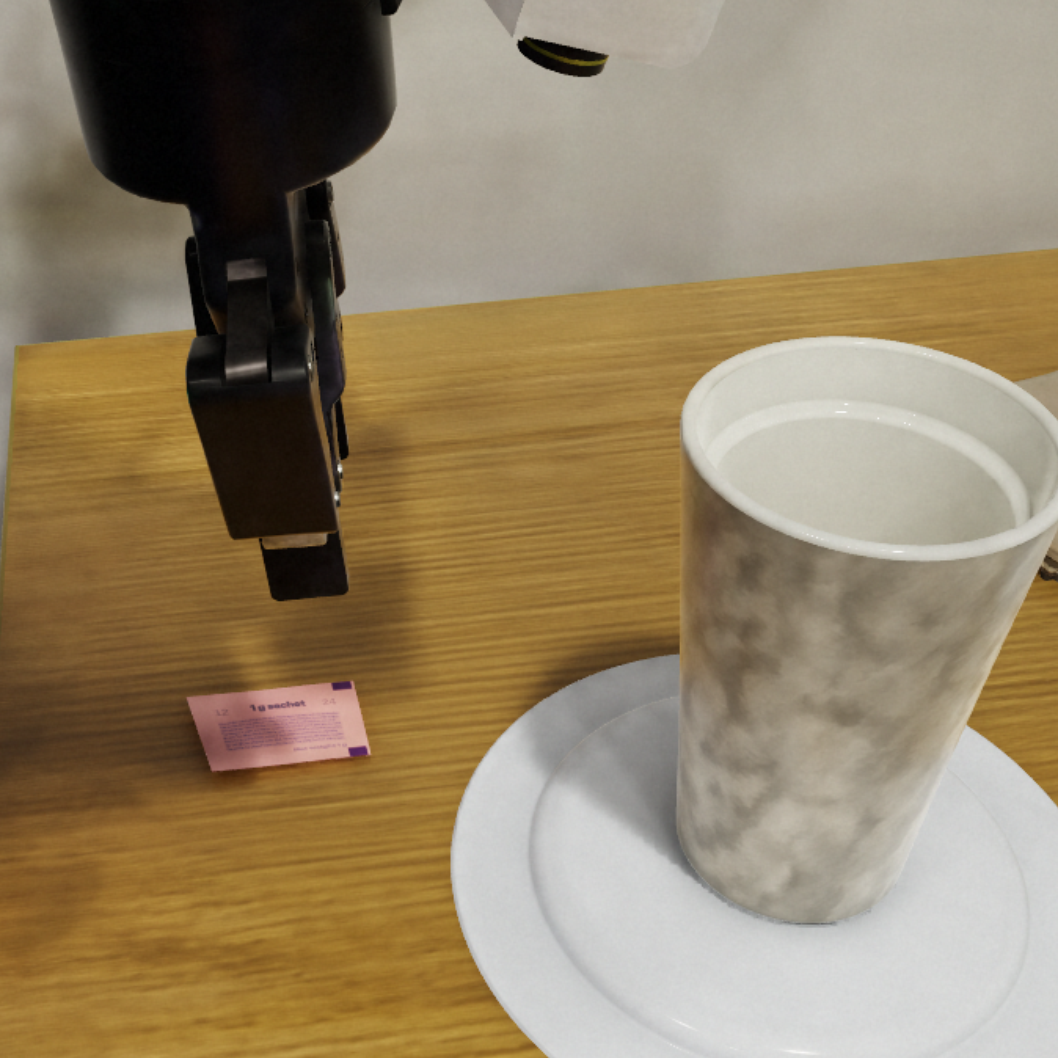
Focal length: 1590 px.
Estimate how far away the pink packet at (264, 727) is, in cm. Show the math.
Actual span: about 5.4 cm
Endpoints: (199, 734), (362, 717)
Span in the image = sqrt((362 - 199)^2 + (734 - 717)^2) = 164 px
Depth = focal length * actual span / span in the image = 1590 * 5.4 / 164 = 52.4 cm
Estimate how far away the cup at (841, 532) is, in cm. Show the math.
Actual span: about 15.6 cm
Endpoints: (689, 863), (926, 348)
Span in the image = sqrt((926 - 689)^2 + (863 - 348)^2) = 567 px
Depth = focal length * actual span / span in the image = 1590 * 15.6 / 567 = 43.7 cm
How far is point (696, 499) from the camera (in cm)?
37.8
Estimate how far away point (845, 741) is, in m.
0.39
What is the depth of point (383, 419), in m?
0.67
